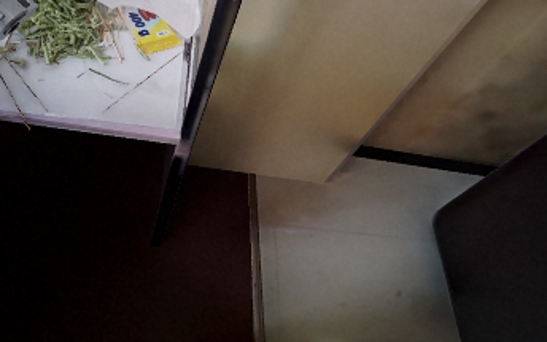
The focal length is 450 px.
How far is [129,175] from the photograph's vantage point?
173.8 centimetres

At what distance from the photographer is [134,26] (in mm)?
1145

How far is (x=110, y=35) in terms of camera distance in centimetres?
110.0

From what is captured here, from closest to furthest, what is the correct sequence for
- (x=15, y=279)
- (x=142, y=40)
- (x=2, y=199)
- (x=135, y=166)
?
(x=142, y=40) → (x=15, y=279) → (x=2, y=199) → (x=135, y=166)

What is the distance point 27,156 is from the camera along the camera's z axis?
5.382 ft

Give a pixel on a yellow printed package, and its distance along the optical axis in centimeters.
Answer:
(155, 34), 115.5 centimeters

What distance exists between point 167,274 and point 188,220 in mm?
220

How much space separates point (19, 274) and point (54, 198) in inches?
11.23

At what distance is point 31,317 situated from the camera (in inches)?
55.12

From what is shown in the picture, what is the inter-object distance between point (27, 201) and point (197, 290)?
26.76 inches

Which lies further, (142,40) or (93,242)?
(93,242)

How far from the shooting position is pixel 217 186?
1.839 metres

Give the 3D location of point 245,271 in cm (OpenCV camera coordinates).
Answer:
(-10.8, 36.7, 170.6)

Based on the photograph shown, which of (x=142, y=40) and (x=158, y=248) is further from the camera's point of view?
(x=158, y=248)

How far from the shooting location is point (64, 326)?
4.656 feet

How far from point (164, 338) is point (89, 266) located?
1.139 feet

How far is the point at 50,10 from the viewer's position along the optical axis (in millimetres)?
1049

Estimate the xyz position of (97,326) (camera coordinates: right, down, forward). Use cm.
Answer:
(-56.4, 49.6, 145.1)
